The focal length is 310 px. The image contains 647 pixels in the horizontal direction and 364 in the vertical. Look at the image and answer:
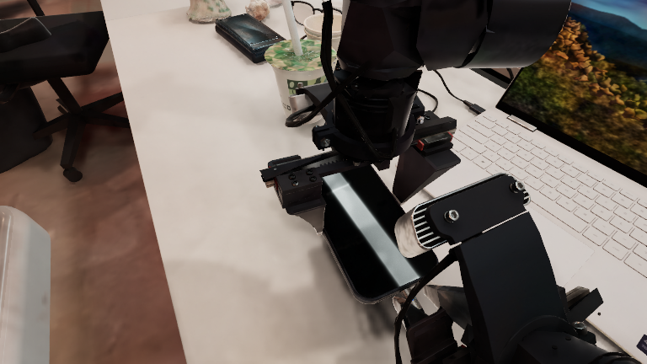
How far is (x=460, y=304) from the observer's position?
22.7 cm

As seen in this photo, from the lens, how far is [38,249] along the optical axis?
13.94 inches

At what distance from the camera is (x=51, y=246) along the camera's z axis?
116.5cm

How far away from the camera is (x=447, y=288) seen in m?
0.239

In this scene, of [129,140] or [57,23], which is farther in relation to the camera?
[129,140]

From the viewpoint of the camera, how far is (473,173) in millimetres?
379

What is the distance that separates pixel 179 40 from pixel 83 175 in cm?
112.2

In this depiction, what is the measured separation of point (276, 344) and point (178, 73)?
49.7 centimetres

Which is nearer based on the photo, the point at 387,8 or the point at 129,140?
the point at 387,8

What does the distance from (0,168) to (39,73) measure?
607 millimetres

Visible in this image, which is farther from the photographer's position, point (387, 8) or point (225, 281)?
point (225, 281)

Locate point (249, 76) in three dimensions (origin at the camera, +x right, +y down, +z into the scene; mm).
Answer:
(-131, -188, 552)

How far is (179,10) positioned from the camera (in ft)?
2.502

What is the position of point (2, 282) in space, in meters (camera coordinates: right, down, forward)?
(-0.304, 0.096, 0.296)

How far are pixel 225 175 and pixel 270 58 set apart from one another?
0.521ft

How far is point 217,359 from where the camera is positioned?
253mm

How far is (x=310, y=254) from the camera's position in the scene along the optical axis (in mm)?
317
